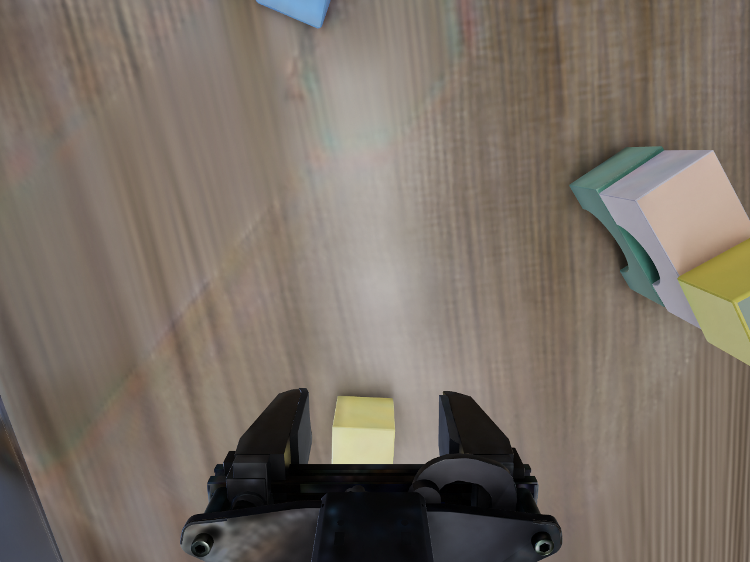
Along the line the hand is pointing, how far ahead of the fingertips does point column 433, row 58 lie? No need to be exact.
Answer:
5 cm.
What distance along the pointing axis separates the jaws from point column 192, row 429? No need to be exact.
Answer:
6 cm.
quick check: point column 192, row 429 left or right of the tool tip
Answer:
Left.
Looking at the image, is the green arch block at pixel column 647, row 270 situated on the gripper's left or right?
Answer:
Right.
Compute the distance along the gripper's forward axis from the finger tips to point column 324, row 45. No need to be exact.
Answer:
5 cm.
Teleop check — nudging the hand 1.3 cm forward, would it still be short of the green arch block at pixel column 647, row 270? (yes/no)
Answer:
Yes.
